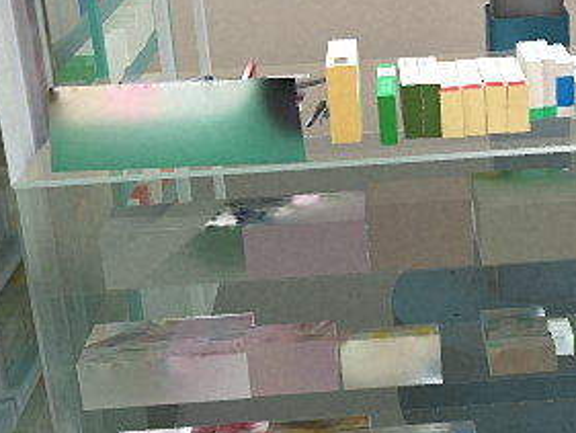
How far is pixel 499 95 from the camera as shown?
55.94 inches

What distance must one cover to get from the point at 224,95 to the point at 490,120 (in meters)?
0.327

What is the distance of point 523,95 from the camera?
1.417 m

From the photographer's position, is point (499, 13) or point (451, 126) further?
point (499, 13)

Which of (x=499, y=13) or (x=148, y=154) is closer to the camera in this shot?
(x=148, y=154)

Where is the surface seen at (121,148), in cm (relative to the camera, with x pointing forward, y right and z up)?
(143.8, -19.8, 8.2)

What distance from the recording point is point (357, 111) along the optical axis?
1441 mm

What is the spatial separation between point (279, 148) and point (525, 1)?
2.598 ft

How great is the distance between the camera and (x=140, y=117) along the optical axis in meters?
1.432

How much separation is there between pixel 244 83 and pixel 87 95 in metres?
0.192

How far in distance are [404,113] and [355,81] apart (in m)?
0.073

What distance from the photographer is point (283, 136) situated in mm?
1406

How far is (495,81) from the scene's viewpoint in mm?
1440

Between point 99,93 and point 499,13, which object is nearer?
point 99,93

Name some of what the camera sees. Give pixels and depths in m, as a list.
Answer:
- green pharmacist sign (132,132): 1.434 m

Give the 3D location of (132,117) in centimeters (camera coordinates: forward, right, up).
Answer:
(143.3, -18.6, 11.9)

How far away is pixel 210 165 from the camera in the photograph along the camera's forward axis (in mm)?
1422

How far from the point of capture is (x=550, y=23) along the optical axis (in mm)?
2010
